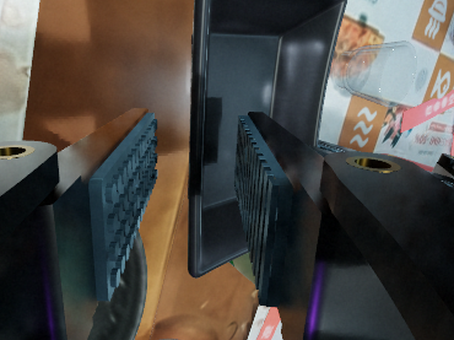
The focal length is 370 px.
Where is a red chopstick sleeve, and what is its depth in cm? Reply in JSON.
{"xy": [415, 119], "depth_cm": 44.9}
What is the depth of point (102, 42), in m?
0.21
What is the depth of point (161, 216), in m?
0.28
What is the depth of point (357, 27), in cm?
33.5
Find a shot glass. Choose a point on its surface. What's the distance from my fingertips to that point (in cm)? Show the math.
Where the fingertips would meet: at (196, 150), depth ≈ 11.1 cm
Shot glass: at (373, 79), depth ≈ 29.7 cm
Forward = object depth - fingertip depth = 29.7 - 11.1 = 18.6 cm
Right of the fingertips ≈ 14.3 cm
Down from the fingertips ≈ -6.9 cm
Total distance = sqrt(forward^2 + right^2 + down^2) = sqrt(18.6^2 + 14.3^2 + (-6.9)^2) = 24.5 cm
